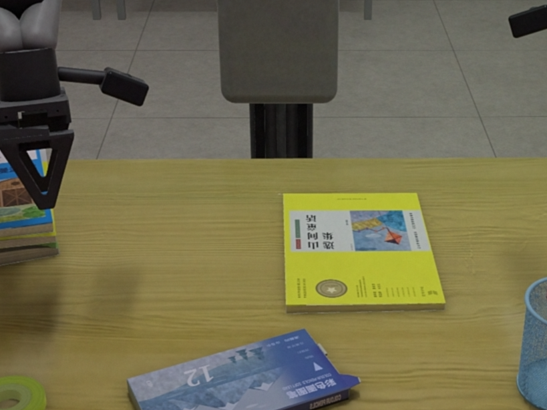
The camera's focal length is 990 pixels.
3D distance between the spot at (107, 286) and the blue pencil cup at pixel (542, 394):
48 centimetres
distance from camera to the yellow book at pixel (386, 262):
112 centimetres
Euclidean distance the yellow book at pixel (386, 262) to the spot at (167, 218):
29 centimetres
the blue pencil cup at pixel (542, 394) observed depth:
90 centimetres
camera-to-blue pencil box at pixel (218, 401) distance:
91 centimetres
front-most of the spot at (167, 218), the spot at (39, 312):
The spot at (39, 312)
closer: the spot at (393, 404) or the spot at (333, 261):
The spot at (393, 404)
the spot at (509, 231) range from camera:
119 centimetres
